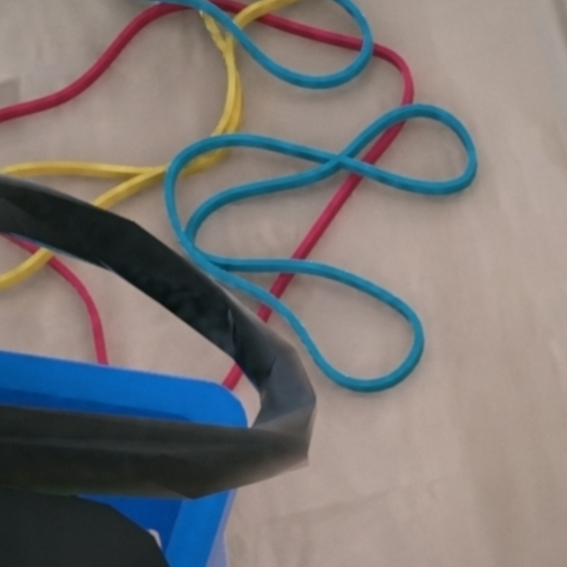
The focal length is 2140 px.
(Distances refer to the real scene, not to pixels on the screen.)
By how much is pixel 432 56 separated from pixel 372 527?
130 millimetres

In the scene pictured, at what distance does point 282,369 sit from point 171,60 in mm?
359

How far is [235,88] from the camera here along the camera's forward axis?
0.533 meters

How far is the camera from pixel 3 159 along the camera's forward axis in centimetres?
54.5

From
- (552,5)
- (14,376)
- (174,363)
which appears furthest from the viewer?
(552,5)

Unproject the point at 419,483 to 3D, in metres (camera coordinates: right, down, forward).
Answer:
(0.030, 0.044, 0.471)

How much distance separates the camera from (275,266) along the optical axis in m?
0.502

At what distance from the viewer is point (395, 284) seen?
1.640ft

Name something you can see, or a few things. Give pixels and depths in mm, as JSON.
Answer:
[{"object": "red rubber band", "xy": [21, 107], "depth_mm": 549}, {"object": "yellow rubber band", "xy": [106, 199], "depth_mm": 524}, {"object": "blue rubber band", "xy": [326, 159], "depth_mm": 516}]

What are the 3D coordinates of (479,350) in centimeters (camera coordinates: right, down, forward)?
(4.4, 1.5, 48.5)

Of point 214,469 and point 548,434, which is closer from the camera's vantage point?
point 214,469

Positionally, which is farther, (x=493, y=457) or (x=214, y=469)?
(x=493, y=457)

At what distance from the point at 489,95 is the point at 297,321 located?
0.079 m

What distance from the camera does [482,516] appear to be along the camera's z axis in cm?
46.3

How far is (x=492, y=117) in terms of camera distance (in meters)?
0.520

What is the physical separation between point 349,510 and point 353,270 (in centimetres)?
6.3

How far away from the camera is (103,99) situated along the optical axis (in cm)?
54.9

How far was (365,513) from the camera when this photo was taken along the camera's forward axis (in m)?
0.469
